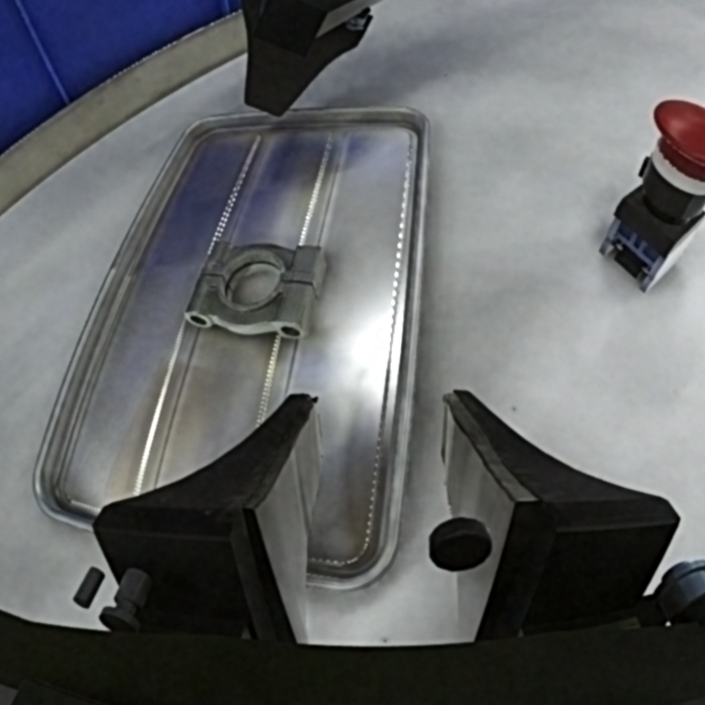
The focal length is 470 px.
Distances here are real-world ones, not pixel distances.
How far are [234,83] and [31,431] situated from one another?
263 mm

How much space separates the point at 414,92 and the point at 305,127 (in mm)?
74

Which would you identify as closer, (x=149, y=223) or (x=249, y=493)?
(x=249, y=493)

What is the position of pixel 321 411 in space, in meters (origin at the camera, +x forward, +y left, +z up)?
(0.169, 0.011, -0.021)

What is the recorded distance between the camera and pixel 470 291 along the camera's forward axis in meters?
0.189

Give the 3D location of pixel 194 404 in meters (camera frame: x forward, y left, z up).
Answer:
(0.176, 0.061, -0.021)

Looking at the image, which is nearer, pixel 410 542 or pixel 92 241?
pixel 410 542

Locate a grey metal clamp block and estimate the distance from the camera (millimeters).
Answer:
[290, 302], 176 millimeters

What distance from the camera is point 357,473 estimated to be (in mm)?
157

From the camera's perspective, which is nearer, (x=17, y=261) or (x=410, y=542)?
(x=410, y=542)

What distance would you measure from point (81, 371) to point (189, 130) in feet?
0.514

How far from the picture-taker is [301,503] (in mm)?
98

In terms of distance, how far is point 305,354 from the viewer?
0.594 feet

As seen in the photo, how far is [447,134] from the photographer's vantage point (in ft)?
0.781

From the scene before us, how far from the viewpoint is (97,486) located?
16.3 cm

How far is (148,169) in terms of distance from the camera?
256 millimetres

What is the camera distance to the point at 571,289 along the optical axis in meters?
0.184

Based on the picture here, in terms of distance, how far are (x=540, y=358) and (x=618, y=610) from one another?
0.126 meters
